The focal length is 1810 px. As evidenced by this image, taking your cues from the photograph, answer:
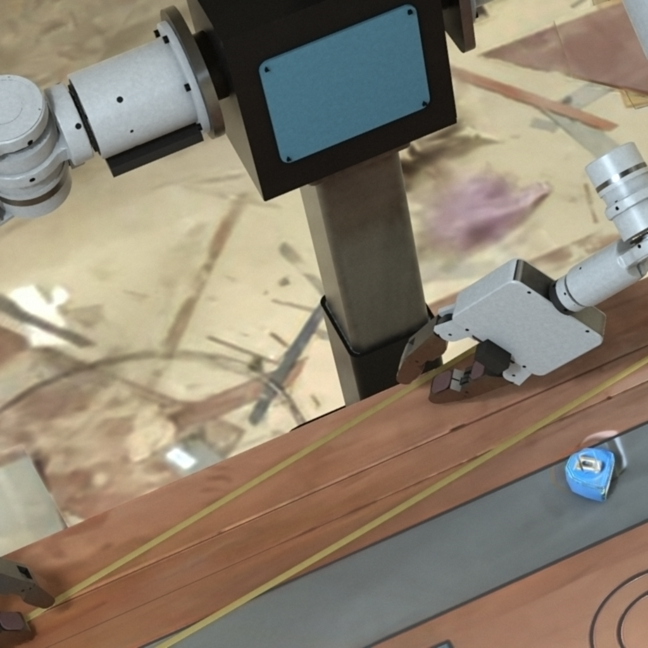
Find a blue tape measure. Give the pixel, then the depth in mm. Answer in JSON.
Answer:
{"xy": [590, 473], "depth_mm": 2306}

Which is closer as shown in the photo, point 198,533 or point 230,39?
point 230,39

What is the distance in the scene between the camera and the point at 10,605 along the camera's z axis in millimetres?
2358

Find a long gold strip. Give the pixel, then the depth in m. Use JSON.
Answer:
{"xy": [297, 457], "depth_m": 2.434}

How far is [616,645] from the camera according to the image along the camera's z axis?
218.0 cm

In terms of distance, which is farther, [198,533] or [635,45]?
[635,45]

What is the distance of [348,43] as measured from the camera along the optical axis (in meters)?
2.250

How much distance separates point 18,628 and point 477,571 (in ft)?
1.911

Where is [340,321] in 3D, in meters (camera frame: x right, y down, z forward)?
(0.024, -0.003, 2.725)

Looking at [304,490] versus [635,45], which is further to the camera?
[635,45]

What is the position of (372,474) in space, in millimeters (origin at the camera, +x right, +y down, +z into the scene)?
(64, 199, 2398)

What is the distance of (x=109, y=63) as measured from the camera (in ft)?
7.391

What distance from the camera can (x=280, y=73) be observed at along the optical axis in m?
2.240

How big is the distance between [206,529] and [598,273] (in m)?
0.630

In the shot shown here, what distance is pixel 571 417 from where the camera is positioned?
240.5 centimetres

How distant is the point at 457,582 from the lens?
2.271m

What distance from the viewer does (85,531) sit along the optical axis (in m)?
2.413

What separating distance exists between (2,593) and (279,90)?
709mm

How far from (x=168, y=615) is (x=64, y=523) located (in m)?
1.280
